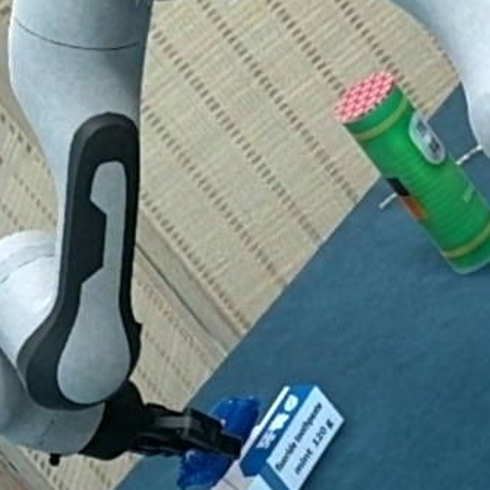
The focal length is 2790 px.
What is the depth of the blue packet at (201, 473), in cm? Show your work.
Actual size ~ 4.0 cm
Edges: (178, 468), (222, 478)
Size in the image = sqrt((222 - 178)**2 + (478 - 468)**2) = 45 px
Distance from the camera = focal length * actual size / size in the image = 2790 * 4.0 / 45 = 248.0 cm
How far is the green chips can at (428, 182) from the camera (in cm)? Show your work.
Actual size ~ 6.5 cm
Edges: (402, 203), (456, 161)
Size in the image = sqrt((456 - 402)**2 + (203 - 161)**2) = 68 px
Distance from the camera = focal length * actual size / size in the image = 2790 * 6.5 / 68 = 266.7 cm
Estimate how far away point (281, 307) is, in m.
2.876
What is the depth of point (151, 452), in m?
2.499
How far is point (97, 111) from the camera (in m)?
2.209
